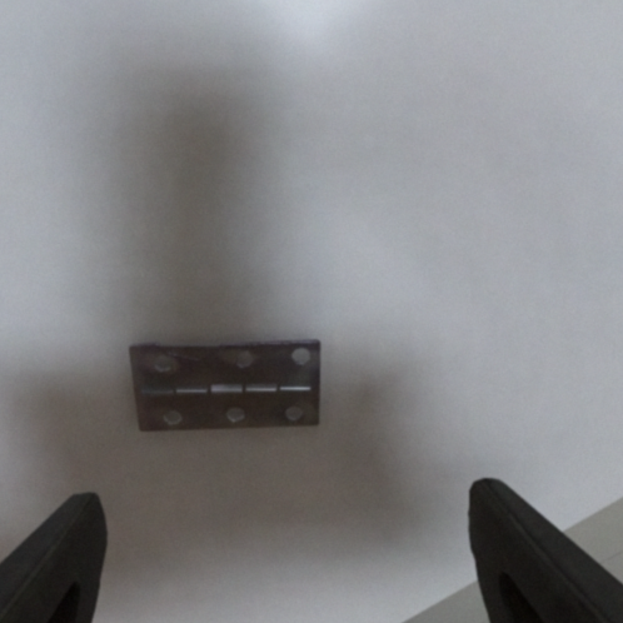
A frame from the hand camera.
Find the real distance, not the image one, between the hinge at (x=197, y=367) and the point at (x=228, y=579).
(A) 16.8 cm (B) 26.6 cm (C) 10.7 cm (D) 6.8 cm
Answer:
C
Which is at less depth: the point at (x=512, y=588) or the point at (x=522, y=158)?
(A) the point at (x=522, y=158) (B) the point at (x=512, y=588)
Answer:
B
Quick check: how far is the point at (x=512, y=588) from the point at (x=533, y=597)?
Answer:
1.2 cm
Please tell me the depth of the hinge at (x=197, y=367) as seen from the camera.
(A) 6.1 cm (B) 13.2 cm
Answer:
B
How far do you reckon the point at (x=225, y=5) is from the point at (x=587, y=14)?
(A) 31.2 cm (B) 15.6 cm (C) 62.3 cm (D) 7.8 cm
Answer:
D
